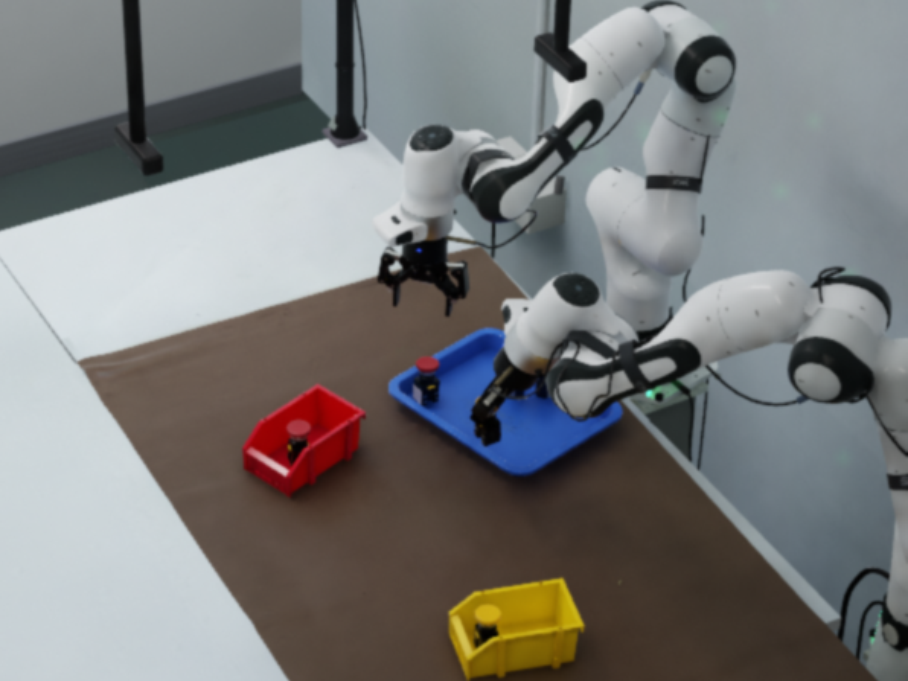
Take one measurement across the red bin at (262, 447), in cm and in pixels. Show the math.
Actual size ~ 19.9 cm
Opposite edges: (254, 473), (354, 406)
Apparent size = sqrt((354 - 254)**2 + (473 - 406)**2) = 120 px
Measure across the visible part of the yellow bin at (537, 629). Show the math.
Actual size ~ 20.3 cm
Opposite edges: (452, 640), (581, 619)
Apparent size = sqrt((581 - 452)**2 + (640 - 619)**2) = 131 px
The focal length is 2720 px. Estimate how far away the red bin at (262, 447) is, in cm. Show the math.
Distance = focal length * actual size / apparent size = 2720 * 19.9 / 120 = 451.1 cm
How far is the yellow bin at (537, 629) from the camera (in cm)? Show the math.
Distance = focal length * actual size / apparent size = 2720 * 20.3 / 131 = 421.5 cm
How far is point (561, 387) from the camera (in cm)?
405.3
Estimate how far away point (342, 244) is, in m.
4.986
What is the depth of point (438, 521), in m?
4.360
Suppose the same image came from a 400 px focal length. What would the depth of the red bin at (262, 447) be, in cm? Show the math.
Distance = focal length * actual size / apparent size = 400 * 19.9 / 120 = 66.3 cm
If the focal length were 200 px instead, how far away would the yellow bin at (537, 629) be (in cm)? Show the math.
Distance = focal length * actual size / apparent size = 200 * 20.3 / 131 = 31.0 cm
